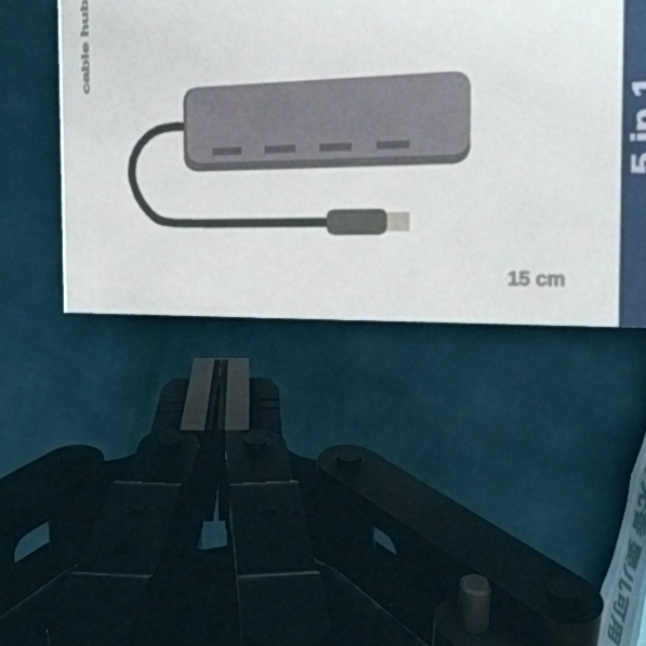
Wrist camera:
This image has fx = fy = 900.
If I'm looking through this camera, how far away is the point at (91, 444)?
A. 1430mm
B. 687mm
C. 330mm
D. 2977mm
C
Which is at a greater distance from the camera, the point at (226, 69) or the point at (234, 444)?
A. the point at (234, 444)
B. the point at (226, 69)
B
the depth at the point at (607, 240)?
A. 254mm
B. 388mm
A
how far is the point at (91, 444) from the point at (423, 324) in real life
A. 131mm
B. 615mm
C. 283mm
A
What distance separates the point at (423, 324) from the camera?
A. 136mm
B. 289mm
B
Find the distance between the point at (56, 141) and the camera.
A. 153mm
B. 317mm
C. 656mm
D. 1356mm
B
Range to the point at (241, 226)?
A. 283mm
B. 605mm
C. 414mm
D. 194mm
A
